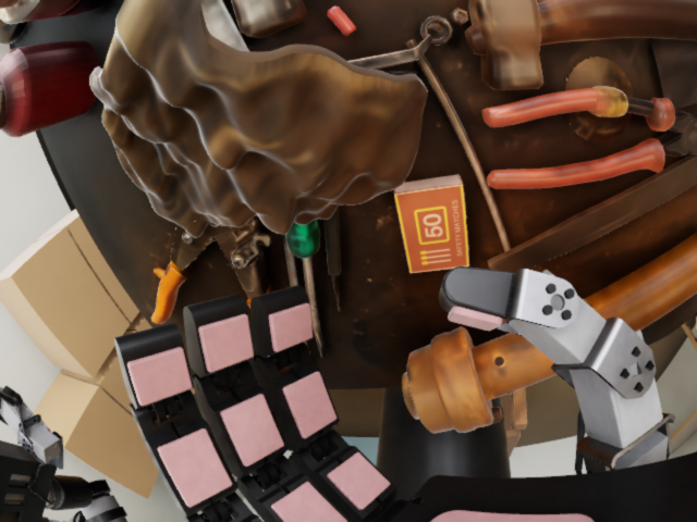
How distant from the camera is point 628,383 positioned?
0.268 feet

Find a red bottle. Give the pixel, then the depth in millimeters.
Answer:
[47, 81], 113 millimeters

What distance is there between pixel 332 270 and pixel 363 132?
0.385 feet

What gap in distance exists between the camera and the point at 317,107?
0.362 ft

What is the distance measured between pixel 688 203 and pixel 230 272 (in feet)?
1.264

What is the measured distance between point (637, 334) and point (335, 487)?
0.154 m

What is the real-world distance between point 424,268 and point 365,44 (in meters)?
0.140

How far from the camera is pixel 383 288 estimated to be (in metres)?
0.239

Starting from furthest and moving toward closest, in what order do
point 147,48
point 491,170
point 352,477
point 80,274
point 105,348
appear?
point 105,348
point 80,274
point 491,170
point 352,477
point 147,48

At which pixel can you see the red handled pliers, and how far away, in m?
(638, 157), 0.131 m

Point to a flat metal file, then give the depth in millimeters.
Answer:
[639, 200], 152 millimeters

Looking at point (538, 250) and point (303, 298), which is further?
point (538, 250)

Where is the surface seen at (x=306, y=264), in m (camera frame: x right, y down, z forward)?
(-0.029, 0.003, 0.219)

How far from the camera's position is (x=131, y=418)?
3.375ft

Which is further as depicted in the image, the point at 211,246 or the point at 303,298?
the point at 211,246

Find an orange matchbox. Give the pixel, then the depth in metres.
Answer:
(444, 238), 0.189 metres

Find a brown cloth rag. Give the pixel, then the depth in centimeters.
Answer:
(303, 131), 11.4 centimeters

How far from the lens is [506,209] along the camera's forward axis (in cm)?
18.7

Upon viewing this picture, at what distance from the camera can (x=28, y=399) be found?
0.832 meters

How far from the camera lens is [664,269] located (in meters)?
0.155

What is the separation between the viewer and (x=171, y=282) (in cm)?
24.6

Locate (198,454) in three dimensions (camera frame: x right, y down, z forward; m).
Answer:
(-0.061, 0.079, 0.105)
